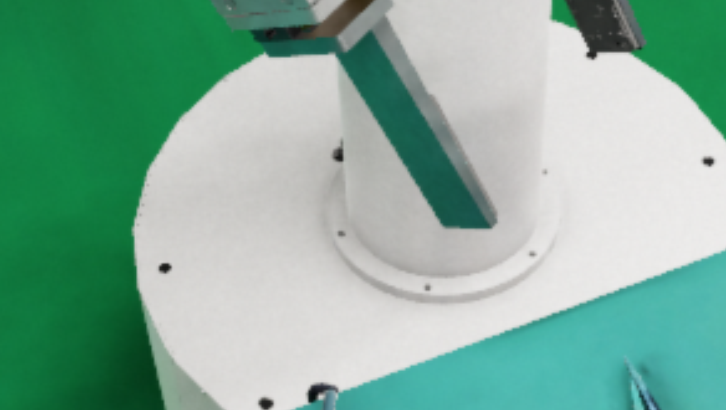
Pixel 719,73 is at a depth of 1.86 meters.
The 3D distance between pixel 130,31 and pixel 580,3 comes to 1.38 meters.
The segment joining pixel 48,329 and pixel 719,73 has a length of 0.78 meters.
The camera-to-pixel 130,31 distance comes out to 1.95 meters.
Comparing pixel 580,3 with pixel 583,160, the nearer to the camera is pixel 580,3.
